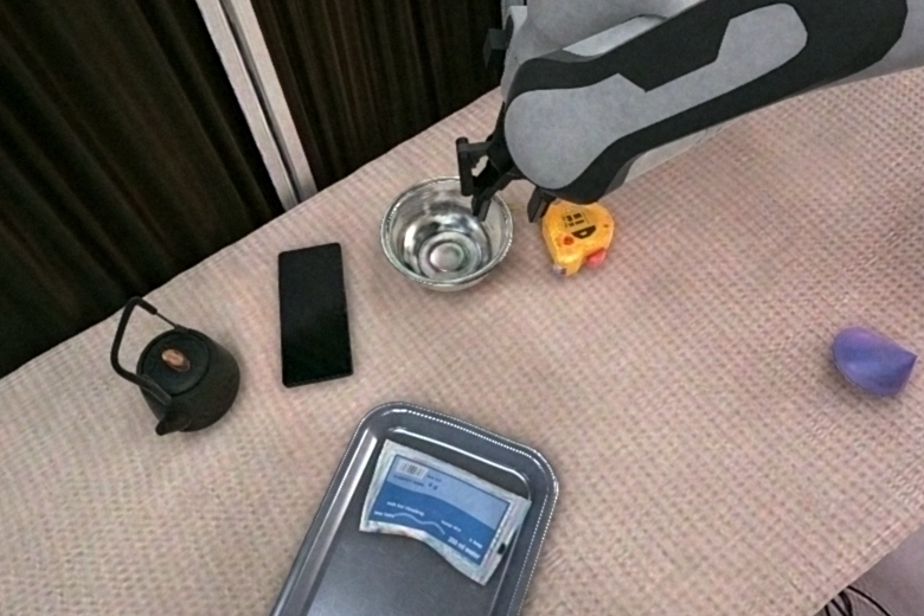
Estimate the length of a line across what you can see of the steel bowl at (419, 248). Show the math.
Real size ≈ 13.4 cm
Opposite edges: (387, 208), (503, 258)
Size in the image = √((503 - 387)² + (258 - 208)²) = 126 px
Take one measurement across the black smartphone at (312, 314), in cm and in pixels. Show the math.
Real size ≈ 7.2 cm
Opposite edges: (279, 318), (347, 311)
Size in the image = √((347 - 279)² + (318 - 311)²) = 68 px
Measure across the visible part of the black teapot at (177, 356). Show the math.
Real size ≈ 8.4 cm
Opposite edges: (149, 407), (193, 329)
Size in the image = √((193 - 149)² + (407 - 329)²) = 90 px
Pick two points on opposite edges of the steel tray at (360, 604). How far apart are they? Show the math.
Real size ≈ 19.2 cm
Opposite edges: (304, 537), (521, 606)
Size in the image = √((521 - 304)² + (606 - 537)²) = 228 px
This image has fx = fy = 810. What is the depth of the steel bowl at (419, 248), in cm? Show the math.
Depth = focal length × real size / size in the image = 810 × 13.4 / 126 = 86.1 cm
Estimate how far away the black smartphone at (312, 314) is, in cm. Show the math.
Depth = focal length × real size / size in the image = 810 × 7.2 / 68 = 85.8 cm
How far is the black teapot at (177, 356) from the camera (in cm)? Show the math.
Depth = focal length × real size / size in the image = 810 × 8.4 / 90 = 75.6 cm
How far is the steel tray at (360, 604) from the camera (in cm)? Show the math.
Depth = focal length × real size / size in the image = 810 × 19.2 / 228 = 68.2 cm
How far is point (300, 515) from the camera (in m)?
0.738
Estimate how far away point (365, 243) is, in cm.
89.2
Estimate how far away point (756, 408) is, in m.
0.740
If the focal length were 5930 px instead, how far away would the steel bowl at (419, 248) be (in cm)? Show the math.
Depth = focal length × real size / size in the image = 5930 × 13.4 / 126 = 630.7 cm
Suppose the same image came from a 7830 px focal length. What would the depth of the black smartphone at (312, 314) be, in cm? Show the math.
Depth = focal length × real size / size in the image = 7830 × 7.2 / 68 = 829.1 cm
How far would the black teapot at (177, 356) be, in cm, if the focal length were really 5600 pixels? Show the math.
Depth = focal length × real size / size in the image = 5600 × 8.4 / 90 = 522.7 cm
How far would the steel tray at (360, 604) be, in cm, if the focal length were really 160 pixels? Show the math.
Depth = focal length × real size / size in the image = 160 × 19.2 / 228 = 13.5 cm
